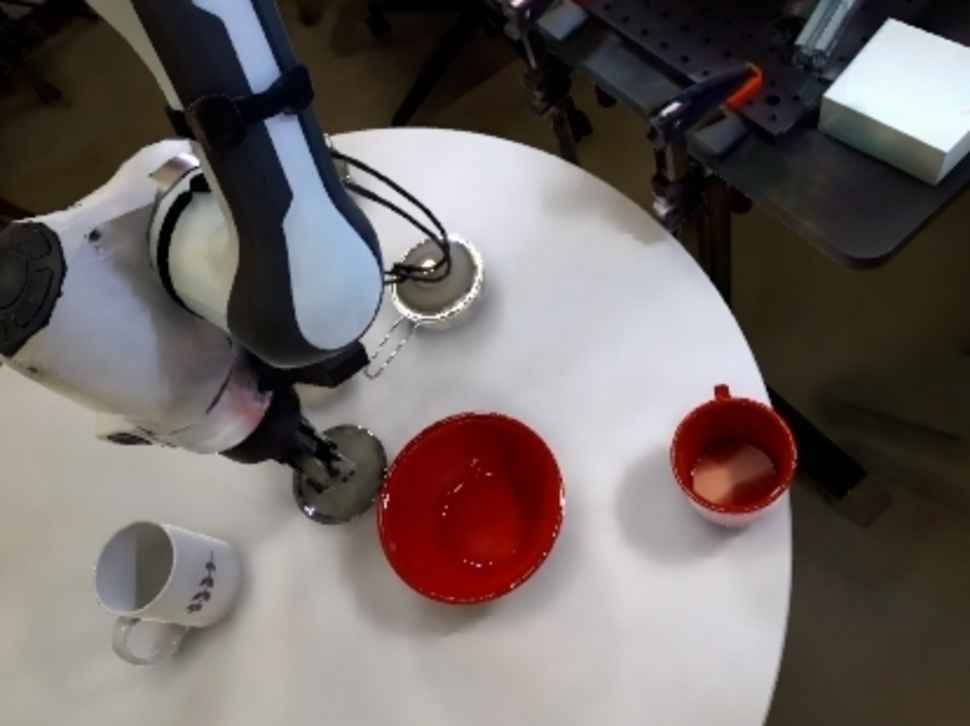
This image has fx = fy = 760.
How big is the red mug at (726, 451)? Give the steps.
Real size ≈ 9.3 cm
Edges: (689, 413), (777, 502)
Apparent size = sqrt((777 - 689)^2 + (502 - 413)^2) = 125 px
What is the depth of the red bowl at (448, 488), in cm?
64.5
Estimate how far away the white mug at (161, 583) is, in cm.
67.8
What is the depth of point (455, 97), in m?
1.86
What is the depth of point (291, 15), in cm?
211.6
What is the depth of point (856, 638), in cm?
123.9
